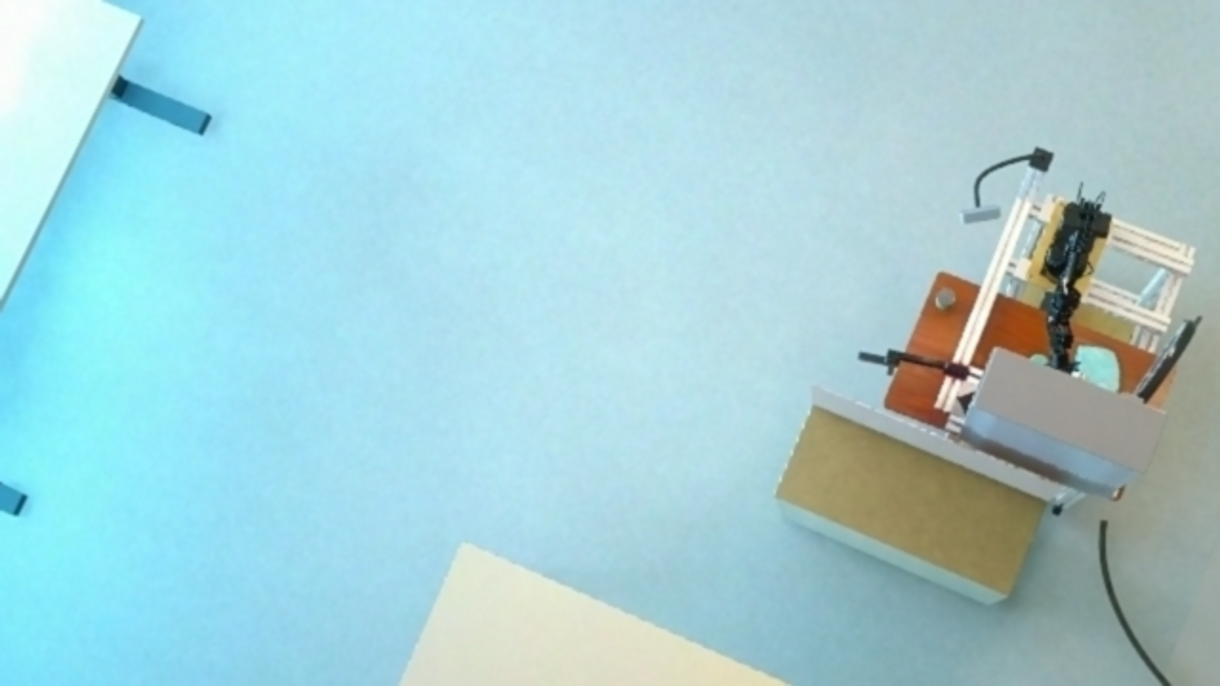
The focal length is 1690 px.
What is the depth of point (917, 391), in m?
4.132
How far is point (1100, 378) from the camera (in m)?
4.070
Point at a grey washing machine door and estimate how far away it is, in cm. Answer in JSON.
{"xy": [1165, 364], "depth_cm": 373.0}
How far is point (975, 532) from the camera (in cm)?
419.7
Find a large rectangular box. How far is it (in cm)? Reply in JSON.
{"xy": [879, 509], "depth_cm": 423.9}
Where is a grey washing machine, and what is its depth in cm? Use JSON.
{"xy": [1039, 439], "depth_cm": 367.0}
